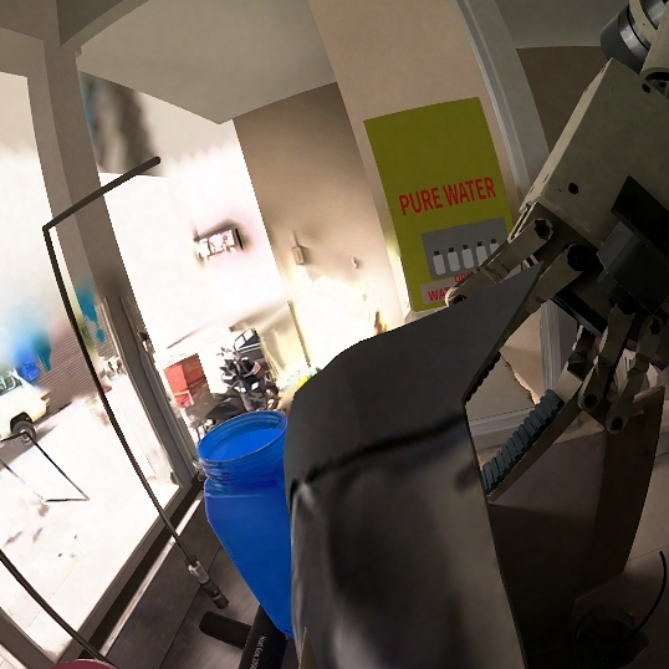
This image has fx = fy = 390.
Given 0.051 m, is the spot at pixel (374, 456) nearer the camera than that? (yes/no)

no

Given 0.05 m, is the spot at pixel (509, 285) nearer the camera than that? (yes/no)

no

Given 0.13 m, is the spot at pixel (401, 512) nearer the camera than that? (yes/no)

yes

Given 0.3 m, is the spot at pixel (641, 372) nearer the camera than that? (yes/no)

yes

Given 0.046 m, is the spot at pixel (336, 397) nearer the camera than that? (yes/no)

no

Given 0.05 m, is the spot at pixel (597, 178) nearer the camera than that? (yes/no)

no

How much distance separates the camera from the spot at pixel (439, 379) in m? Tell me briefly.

Close to 0.092 m.

